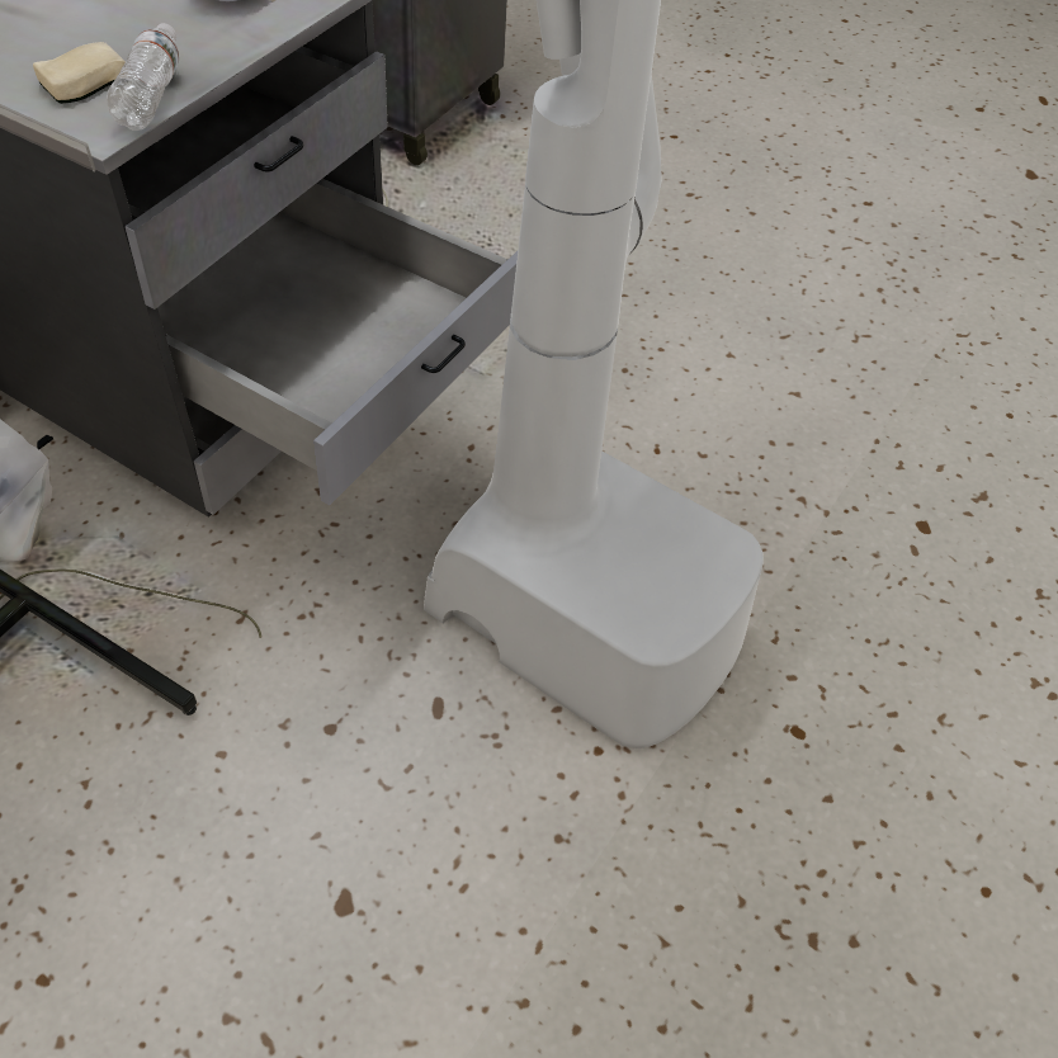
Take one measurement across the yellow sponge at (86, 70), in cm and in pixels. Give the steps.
True size ≈ 11.8 cm
Endpoints: (43, 86), (121, 58)
Apparent size = √((121 - 43)² + (86 - 58)²) = 83 px
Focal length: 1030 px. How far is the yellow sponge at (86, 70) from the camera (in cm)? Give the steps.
Distance = focal length · true size / apparent size = 1030 · 11.8 / 83 = 146.4 cm
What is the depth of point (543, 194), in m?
1.269
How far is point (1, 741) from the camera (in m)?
1.785
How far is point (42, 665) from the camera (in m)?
1.871
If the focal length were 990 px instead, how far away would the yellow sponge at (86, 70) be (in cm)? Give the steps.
Distance = focal length · true size / apparent size = 990 · 11.8 / 83 = 140.7 cm
